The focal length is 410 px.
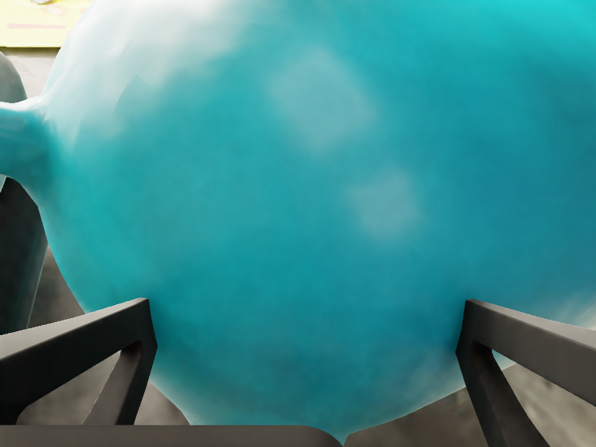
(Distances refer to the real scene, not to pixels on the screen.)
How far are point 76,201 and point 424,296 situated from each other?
10.6 cm

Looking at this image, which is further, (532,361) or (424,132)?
(424,132)

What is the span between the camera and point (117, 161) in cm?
11.5

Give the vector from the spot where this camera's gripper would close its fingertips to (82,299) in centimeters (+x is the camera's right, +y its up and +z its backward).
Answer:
(-7.7, 0.2, -1.7)

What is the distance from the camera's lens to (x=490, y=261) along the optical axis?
11.8 cm

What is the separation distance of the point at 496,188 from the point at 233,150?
0.074 meters

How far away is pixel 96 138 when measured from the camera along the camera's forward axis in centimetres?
12.0

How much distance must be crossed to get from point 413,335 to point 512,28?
0.374 feet

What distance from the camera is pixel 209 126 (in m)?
0.106

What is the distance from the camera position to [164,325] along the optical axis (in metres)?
0.120

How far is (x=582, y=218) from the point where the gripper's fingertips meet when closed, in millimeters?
99

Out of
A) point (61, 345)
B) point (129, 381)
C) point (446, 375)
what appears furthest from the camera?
point (446, 375)

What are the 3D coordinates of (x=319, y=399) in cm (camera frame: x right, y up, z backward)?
(0.6, -5.2, -12.2)

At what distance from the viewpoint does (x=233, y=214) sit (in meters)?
0.104

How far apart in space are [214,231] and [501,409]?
8.4cm

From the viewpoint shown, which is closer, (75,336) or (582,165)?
(75,336)

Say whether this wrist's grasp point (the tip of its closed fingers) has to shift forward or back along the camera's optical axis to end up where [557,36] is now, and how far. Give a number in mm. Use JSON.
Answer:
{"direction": "forward", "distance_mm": 30}

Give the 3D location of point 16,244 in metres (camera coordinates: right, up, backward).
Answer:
(-0.194, -0.014, -0.285)

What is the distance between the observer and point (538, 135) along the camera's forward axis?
0.130 meters

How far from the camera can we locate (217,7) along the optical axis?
11.7 centimetres

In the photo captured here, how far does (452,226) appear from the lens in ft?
0.361

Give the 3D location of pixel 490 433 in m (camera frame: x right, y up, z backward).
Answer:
(0.048, -0.052, -0.103)

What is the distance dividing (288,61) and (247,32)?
0.015 meters

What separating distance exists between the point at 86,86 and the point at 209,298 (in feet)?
0.249

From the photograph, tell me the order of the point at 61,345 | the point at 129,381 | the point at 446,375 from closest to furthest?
1. the point at 61,345
2. the point at 129,381
3. the point at 446,375

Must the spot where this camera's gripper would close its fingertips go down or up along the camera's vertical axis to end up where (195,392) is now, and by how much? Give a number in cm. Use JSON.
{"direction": "down", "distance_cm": 2.7}

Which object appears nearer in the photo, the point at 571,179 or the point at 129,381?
the point at 129,381
